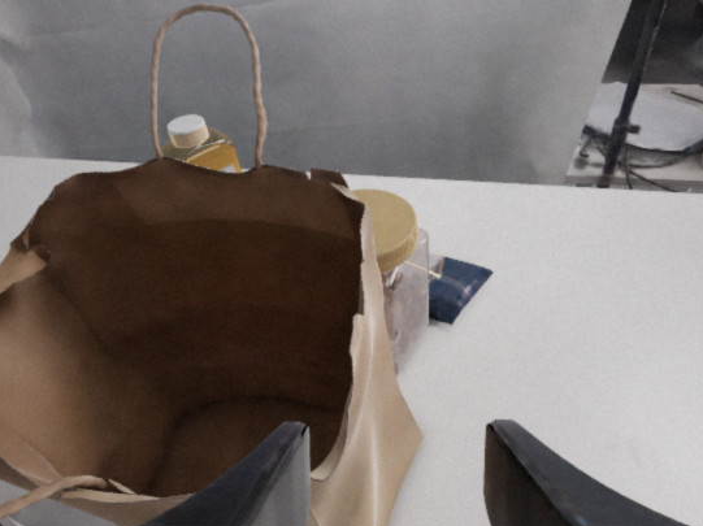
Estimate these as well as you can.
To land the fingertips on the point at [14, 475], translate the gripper 0.138 m to the left, 0.040 m down and 0.049 m forward.
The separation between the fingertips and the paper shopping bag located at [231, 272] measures 0.286 m.
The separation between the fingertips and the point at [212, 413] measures 0.402 m.
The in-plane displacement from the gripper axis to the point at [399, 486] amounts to 0.012 m to the right and 0.186 m down.
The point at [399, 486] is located 0.315 m from the end effector's fingertips.
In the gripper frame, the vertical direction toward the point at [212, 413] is down.
